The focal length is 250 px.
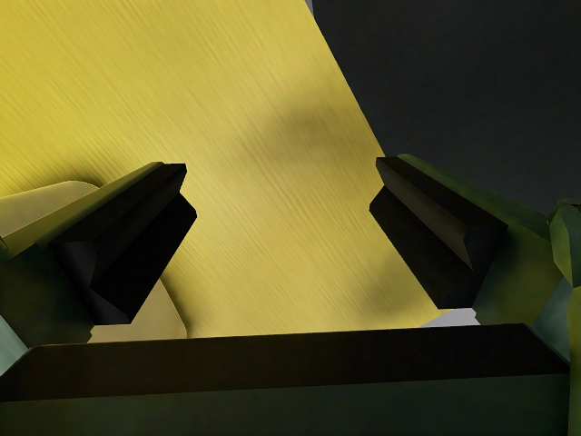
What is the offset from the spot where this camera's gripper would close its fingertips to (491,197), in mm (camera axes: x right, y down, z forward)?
(47, 11, -47)

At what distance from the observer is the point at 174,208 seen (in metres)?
0.085

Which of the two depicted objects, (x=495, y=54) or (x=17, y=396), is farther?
(x=495, y=54)

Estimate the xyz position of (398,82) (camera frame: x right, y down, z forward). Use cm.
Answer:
(21.5, -27.1, 50.0)

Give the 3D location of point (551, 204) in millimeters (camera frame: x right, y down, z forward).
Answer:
(343, -17, 329)

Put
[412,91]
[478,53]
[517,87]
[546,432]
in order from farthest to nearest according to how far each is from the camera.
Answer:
[412,91], [478,53], [517,87], [546,432]

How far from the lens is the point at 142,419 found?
0.019m

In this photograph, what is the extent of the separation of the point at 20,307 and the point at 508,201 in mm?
90

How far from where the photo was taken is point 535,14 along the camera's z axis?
9.12 inches

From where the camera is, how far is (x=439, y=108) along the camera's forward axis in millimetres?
423

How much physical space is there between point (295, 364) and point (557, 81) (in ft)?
1.204

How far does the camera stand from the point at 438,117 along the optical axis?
17.36 inches

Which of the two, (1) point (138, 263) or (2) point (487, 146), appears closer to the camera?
(1) point (138, 263)

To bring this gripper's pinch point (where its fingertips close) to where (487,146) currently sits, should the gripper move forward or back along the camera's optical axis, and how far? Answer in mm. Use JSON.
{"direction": "forward", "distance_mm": 269}

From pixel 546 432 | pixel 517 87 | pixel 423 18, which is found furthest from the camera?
pixel 423 18

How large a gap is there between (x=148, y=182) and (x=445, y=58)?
0.445 meters

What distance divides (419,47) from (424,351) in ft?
1.657

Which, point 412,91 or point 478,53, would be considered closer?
point 478,53

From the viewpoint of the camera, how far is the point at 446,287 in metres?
0.054

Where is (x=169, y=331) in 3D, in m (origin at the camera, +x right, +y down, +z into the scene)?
(-0.131, 0.123, 0.270)

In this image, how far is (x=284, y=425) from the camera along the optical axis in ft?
0.061

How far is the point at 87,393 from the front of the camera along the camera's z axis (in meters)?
0.021

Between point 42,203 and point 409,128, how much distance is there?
0.610 meters

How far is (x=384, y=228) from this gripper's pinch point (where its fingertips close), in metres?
0.043

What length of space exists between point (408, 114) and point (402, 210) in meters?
0.540

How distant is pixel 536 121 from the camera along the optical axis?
0.282m

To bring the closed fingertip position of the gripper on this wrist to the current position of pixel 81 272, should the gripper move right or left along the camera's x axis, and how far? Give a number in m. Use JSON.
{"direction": "left", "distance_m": 0.036}
